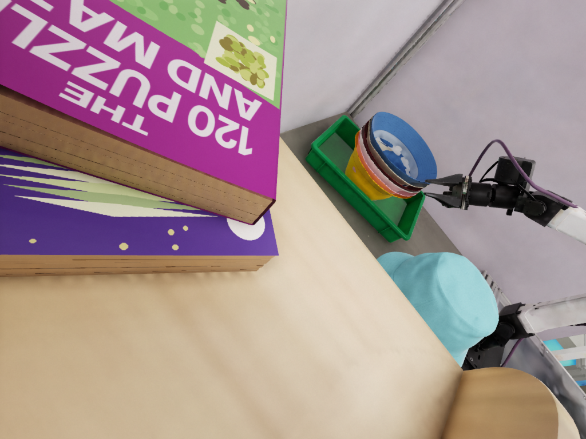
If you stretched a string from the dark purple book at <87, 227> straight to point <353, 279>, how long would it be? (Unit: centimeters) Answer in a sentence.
As the crow flies, the dark purple book at <87, 227> to point <353, 279> is 13.0 centimetres.

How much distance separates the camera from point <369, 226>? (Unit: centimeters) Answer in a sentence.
Point <369, 226> is at a depth of 91.6 centimetres.

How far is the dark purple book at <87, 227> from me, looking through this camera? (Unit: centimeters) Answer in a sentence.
The camera sees the dark purple book at <87, 227> at a depth of 10.2 centimetres.

